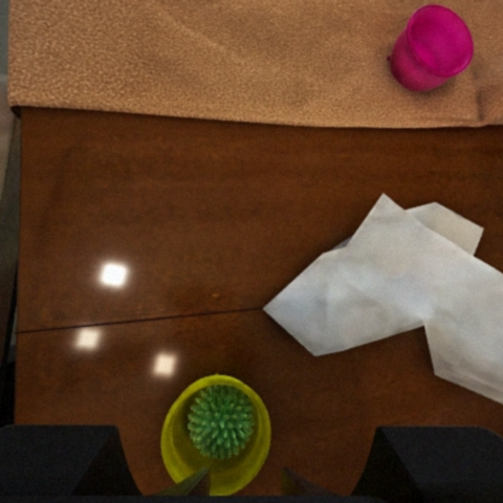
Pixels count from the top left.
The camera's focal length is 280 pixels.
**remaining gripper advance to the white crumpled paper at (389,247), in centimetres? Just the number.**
9.4

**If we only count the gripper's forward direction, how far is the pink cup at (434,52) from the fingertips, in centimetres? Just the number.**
16.8

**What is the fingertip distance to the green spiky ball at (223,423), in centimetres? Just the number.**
2.5

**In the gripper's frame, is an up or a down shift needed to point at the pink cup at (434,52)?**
up

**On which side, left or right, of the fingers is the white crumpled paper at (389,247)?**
right

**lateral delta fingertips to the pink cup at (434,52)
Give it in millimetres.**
167 right

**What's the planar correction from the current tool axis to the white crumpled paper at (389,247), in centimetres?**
10.6 right; 9.1 up

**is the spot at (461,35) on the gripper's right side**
yes

